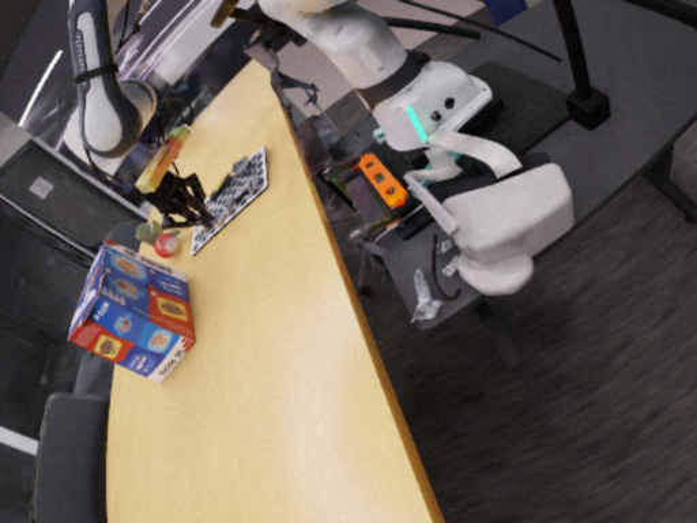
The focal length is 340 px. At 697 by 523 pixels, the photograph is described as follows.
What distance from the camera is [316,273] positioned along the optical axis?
50.2 centimetres

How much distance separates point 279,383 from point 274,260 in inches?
8.95

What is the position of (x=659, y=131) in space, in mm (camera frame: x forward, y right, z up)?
(348, 495, 207)

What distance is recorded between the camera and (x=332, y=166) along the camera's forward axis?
0.728 metres

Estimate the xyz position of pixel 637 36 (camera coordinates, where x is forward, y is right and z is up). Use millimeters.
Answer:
(430, 639, 497)

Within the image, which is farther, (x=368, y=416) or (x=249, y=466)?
(x=249, y=466)

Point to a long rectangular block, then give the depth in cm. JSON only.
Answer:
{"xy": [395, 196], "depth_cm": 57.1}

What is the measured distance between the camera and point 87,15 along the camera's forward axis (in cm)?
26.6

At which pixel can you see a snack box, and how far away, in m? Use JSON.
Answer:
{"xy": [135, 339], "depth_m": 0.540}

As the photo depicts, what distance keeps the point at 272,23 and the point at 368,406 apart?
0.727 metres

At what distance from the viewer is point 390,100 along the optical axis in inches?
19.79

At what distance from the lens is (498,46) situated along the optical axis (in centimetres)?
68.4

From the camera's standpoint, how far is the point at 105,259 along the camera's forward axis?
0.565 m

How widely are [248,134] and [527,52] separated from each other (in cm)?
89.6

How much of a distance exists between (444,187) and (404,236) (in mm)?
115

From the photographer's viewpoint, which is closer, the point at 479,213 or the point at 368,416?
the point at 368,416

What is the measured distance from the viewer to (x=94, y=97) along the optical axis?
33.0 cm

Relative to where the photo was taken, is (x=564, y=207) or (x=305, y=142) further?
(x=305, y=142)

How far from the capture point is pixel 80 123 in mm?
343
